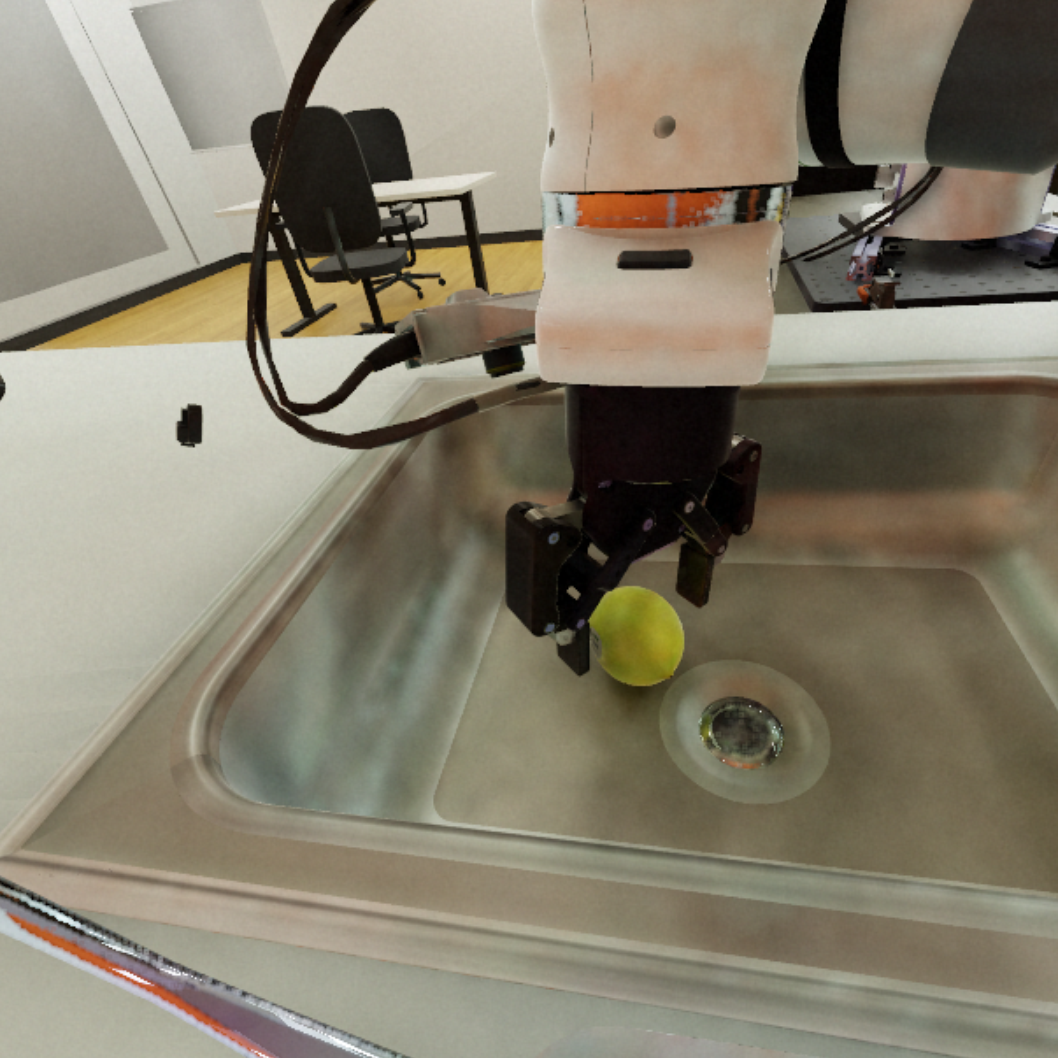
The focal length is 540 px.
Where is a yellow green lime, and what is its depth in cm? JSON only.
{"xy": [643, 636], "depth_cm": 29.1}
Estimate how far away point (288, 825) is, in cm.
16.0
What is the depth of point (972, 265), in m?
0.603
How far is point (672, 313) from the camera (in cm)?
14.0
